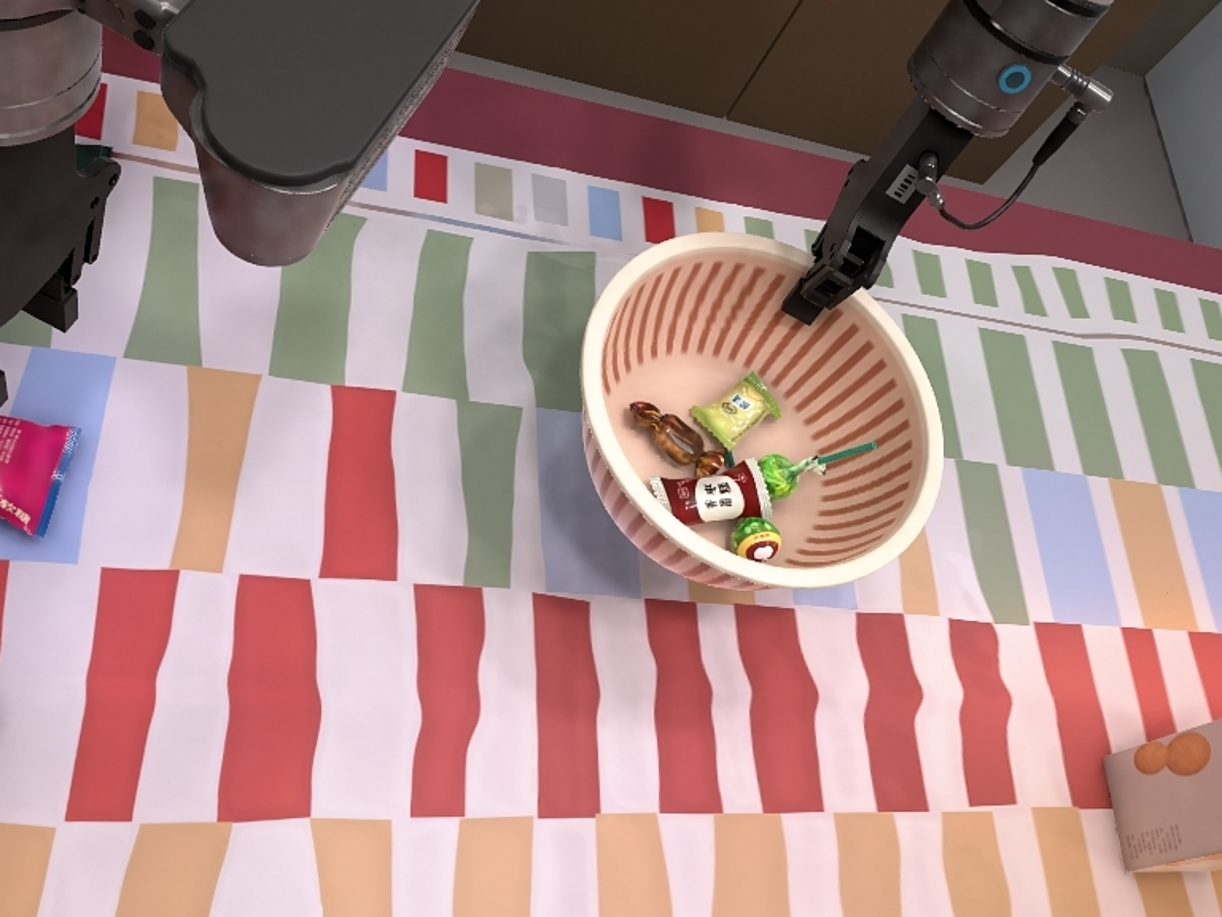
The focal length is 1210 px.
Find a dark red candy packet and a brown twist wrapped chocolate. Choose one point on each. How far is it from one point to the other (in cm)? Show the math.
Dark red candy packet: pixel (692, 499), depth ≈ 61.3 cm
Brown twist wrapped chocolate: pixel (707, 465), depth ≈ 63.3 cm
Offset across the image ≈ 1.8 cm
Depth offset = 63.3 - 61.3 = 2.0 cm
Straight-line distance = √(offset across the image² + depth offset²) = √(1.8² + 2.0²) = 2.7 cm
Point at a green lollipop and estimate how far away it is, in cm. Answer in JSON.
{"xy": [788, 475], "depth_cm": 63.8}
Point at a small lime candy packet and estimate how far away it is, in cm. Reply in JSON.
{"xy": [724, 422], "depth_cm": 65.4}
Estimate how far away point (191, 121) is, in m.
0.249
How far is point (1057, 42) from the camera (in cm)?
50.1
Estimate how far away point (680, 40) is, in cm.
175.1
